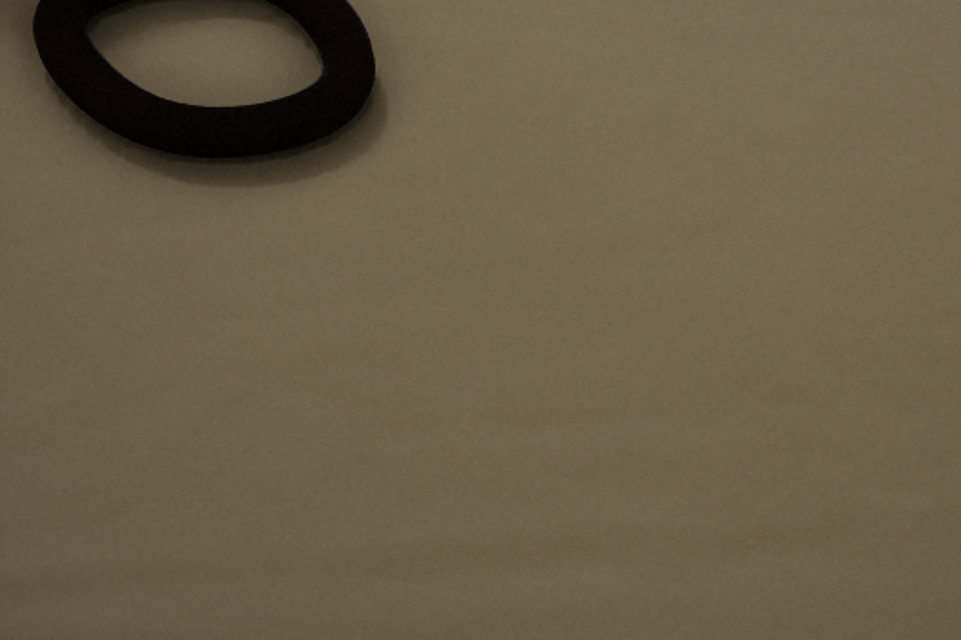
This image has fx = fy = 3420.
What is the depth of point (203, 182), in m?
0.547
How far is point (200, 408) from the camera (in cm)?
51.0
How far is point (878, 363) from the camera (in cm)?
54.0
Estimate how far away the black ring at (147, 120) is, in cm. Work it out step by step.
Real span: about 5.4 cm
Opposite edges: (38, 49), (371, 49)
Span in pixels = 371 - 38 = 333 px
Depth = focal length * real span / span in pixels = 3420 * 5.4 / 333 = 55.5 cm
